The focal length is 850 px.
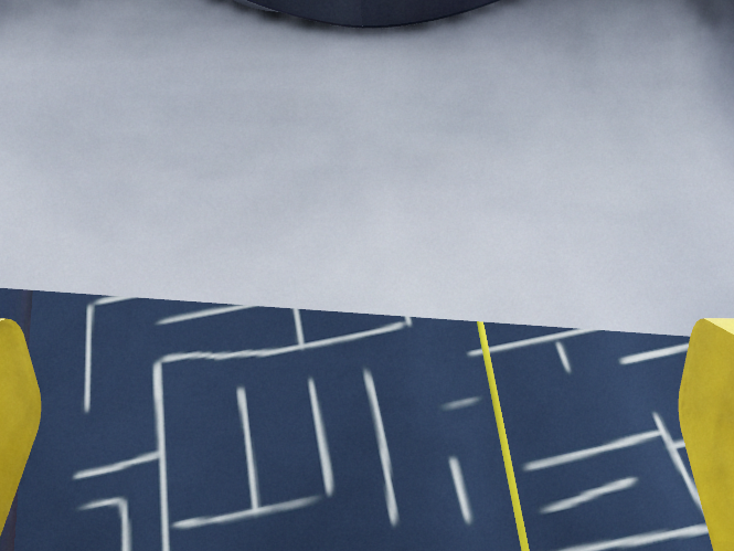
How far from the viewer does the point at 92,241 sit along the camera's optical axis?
21.3 centimetres

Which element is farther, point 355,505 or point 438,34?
point 438,34

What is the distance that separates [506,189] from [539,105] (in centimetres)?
3.3

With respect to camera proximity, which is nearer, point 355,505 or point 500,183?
point 355,505

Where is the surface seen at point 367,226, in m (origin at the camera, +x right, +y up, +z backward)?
(0.000, 0.012, -0.209)

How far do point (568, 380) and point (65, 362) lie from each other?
110mm

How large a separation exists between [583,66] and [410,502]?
0.452 ft

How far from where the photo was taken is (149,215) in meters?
0.217

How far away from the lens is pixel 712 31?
23.3cm

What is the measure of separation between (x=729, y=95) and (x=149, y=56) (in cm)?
16.4

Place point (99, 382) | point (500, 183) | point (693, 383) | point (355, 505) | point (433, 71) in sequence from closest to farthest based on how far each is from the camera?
point (693, 383), point (355, 505), point (99, 382), point (500, 183), point (433, 71)

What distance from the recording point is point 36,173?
229 mm

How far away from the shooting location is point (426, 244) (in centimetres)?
20.4

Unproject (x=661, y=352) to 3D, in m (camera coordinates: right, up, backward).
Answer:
(0.064, -0.017, -0.181)

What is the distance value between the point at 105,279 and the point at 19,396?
110 millimetres

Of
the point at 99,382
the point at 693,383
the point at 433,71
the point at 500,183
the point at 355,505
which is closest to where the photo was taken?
the point at 693,383

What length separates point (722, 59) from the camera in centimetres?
22.3

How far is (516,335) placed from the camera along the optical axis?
0.187 meters

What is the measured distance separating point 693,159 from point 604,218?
30mm

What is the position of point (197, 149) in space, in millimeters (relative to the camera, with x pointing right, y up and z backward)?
(-45, 34, -230)

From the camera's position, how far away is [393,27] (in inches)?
9.89

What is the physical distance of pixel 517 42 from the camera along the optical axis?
0.249 m

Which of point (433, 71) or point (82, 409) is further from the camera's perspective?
point (433, 71)
